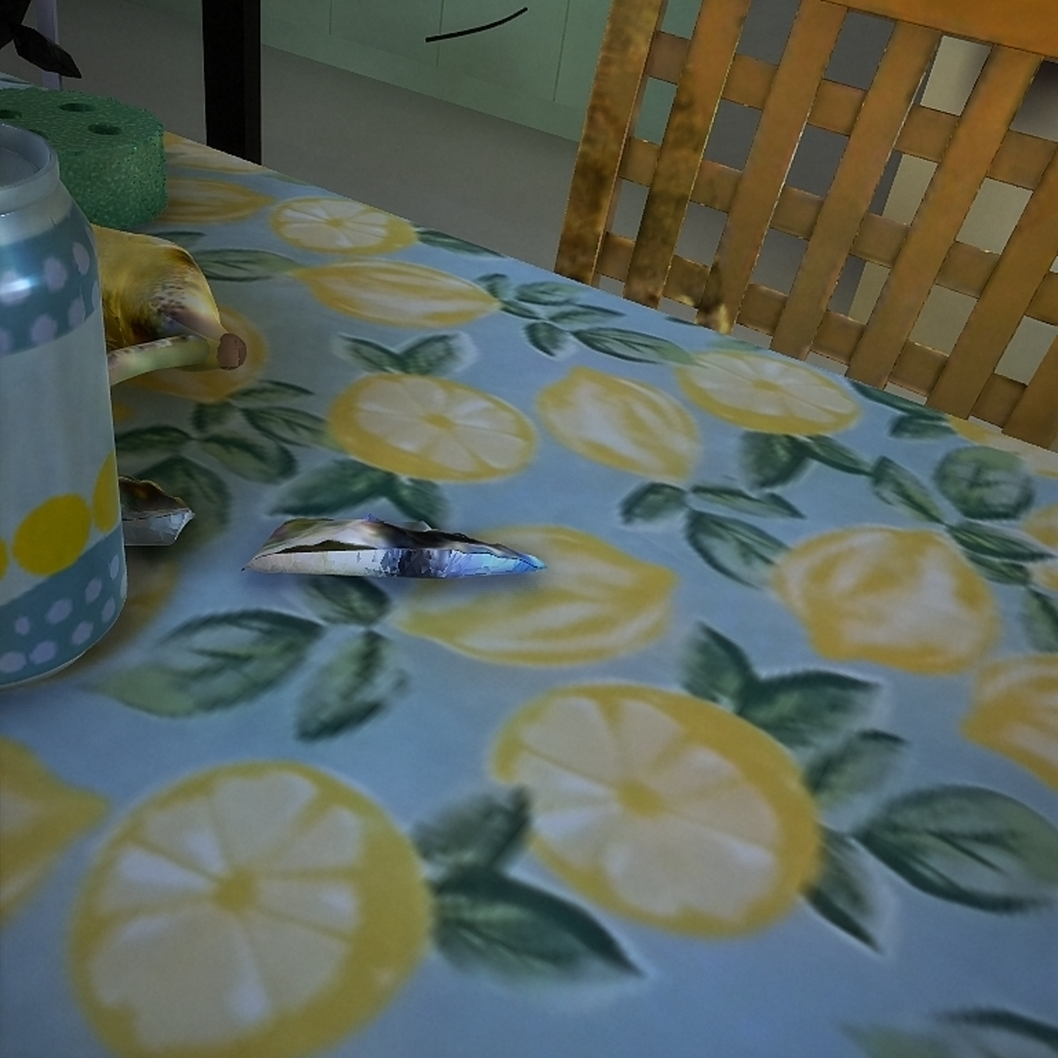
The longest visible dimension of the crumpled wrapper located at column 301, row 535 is 0.074 metres.
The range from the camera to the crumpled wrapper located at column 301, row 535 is 0.312 metres.
